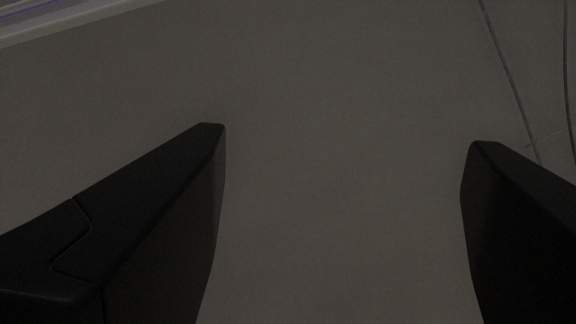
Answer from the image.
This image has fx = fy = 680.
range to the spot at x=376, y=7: 5.2 inches.
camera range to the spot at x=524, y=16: 5.2 inches.
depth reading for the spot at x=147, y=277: 2.7 inches.
